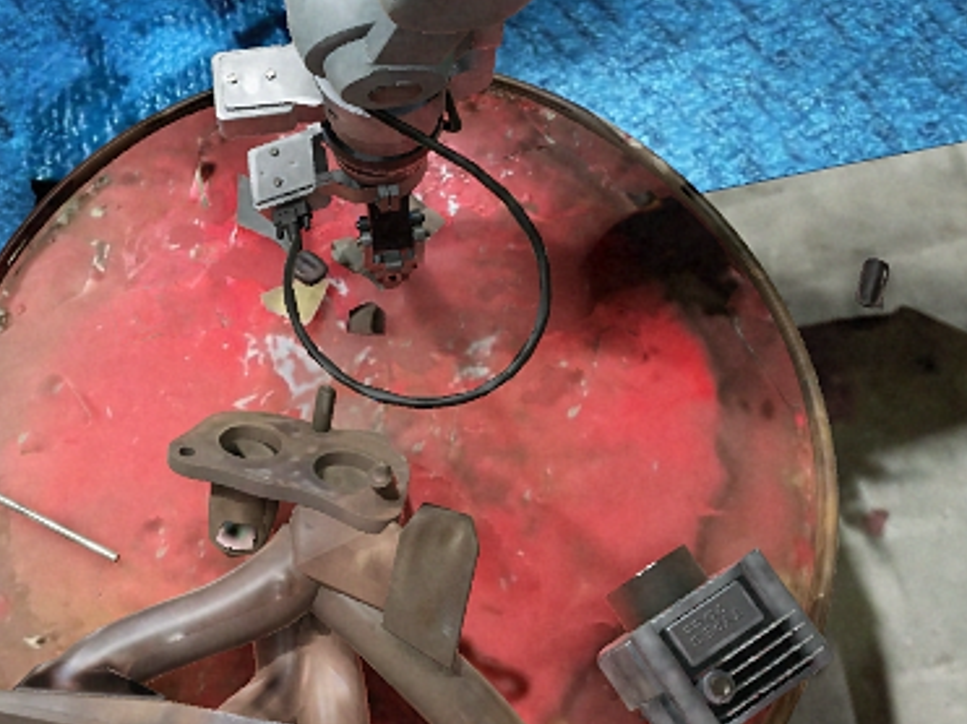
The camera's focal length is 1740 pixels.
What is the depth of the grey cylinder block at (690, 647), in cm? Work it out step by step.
True size ≈ 10.8 cm
Edges: (621, 697), (782, 583)
Size in the image = √((782 - 621)² + (697 - 583)²) = 197 px
Distance = focal length · true size / size in the image = 1740 · 10.8 / 197 = 95.4 cm
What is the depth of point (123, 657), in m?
0.98
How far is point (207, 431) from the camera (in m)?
1.03
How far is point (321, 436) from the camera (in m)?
1.03
